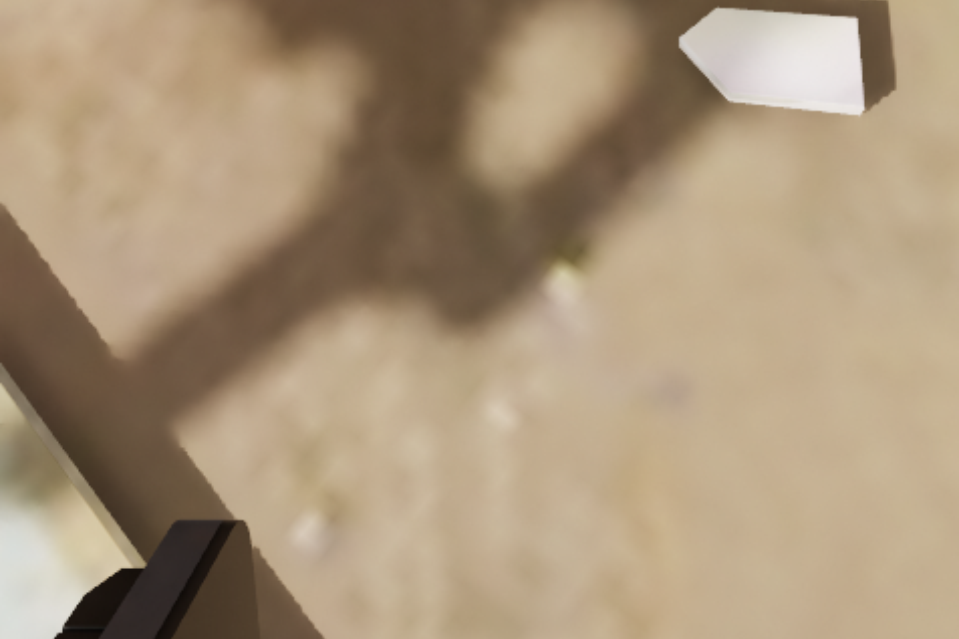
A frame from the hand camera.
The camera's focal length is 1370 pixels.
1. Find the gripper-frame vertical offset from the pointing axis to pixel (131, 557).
5.1 centimetres down
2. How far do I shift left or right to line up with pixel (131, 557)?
9.0 centimetres to the left
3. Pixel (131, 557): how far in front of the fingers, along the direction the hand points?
8.7 centimetres
